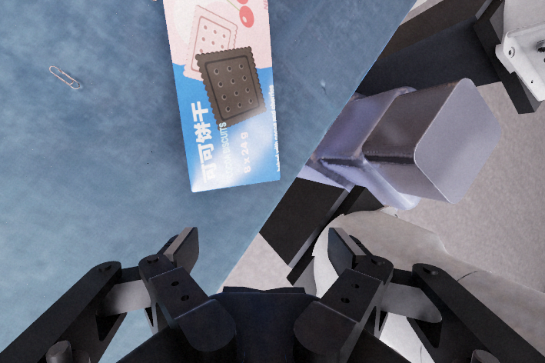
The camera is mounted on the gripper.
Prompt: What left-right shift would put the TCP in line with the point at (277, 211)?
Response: For the point at (277, 211): 3.2 centimetres right.

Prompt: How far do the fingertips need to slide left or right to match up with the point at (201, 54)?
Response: 5.6 centimetres left.

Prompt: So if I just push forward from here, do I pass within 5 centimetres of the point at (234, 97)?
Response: nope

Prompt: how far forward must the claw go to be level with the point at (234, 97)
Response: Around 8.3 centimetres to go.

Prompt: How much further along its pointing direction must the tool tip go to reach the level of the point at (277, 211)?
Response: Close to 28.1 centimetres.

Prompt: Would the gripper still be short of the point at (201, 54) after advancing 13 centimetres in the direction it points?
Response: nope

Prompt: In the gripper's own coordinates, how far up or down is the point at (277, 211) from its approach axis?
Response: Move the gripper 7.7 centimetres down.

